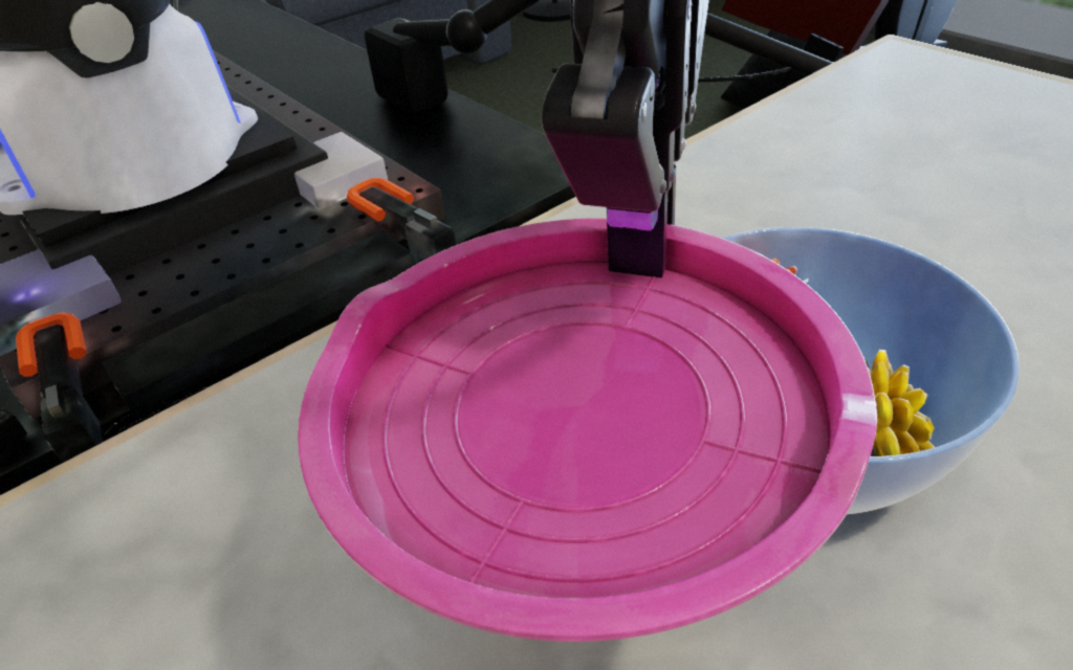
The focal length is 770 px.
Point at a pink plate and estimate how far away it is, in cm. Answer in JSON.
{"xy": [510, 367], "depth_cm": 27.1}
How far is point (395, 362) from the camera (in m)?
0.28
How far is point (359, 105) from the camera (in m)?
0.76
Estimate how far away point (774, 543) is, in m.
0.19
